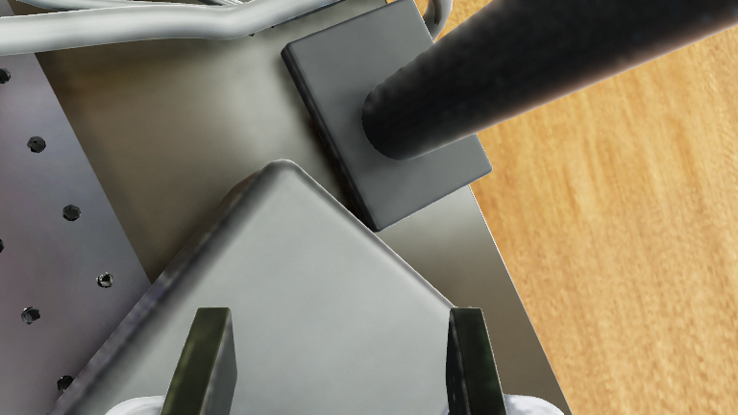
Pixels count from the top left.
How far does the camera sit from the spot at (680, 331)?
(1) 53.5 in (2) 216.9 in (3) 107.8 in
=> 1
Under 10 in from the camera, the spot at (682, 5)?
(1) No (2) Yes
=> 2
For this image, determine the depth of the spot at (640, 379).
(1) 27.2 in (2) 186.9 in (3) 51.8 in (4) 98.4 in
=> 3
